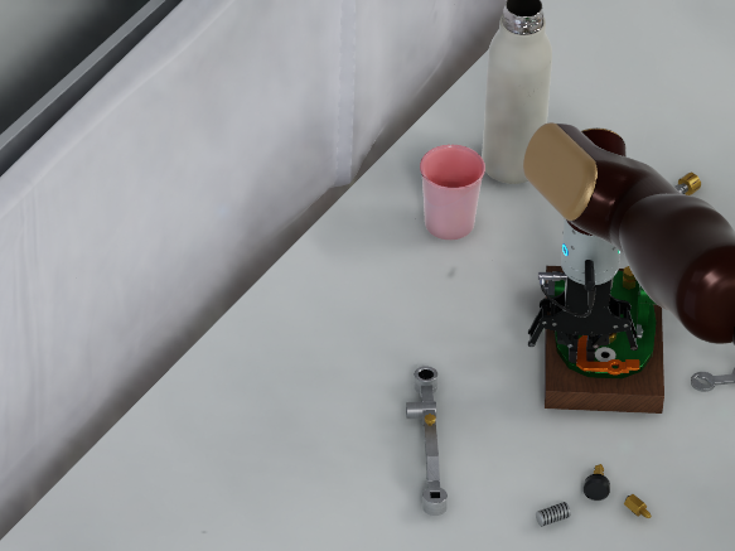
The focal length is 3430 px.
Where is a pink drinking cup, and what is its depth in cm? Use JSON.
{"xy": [450, 217], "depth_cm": 357.8}
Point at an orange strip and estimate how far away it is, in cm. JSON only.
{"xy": [581, 361], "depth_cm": 340.8}
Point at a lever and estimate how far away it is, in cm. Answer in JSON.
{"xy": [428, 383], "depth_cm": 344.1}
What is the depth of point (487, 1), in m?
3.956
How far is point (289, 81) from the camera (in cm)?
359.3
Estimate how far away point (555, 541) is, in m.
3.322
